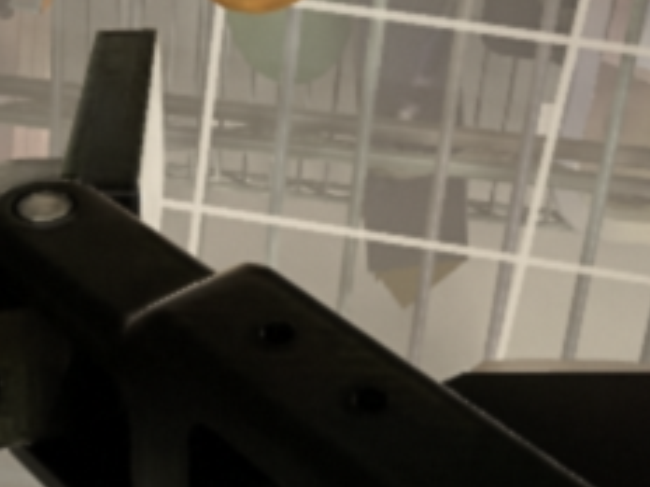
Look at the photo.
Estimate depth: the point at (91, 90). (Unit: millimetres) ~136mm.
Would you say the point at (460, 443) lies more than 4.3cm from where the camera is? Yes.
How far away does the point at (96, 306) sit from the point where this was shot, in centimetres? ~10.1cm.
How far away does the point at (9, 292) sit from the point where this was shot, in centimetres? ~11.2cm.
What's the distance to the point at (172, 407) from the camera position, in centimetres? ~9.5cm.
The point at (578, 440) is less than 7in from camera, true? Yes.
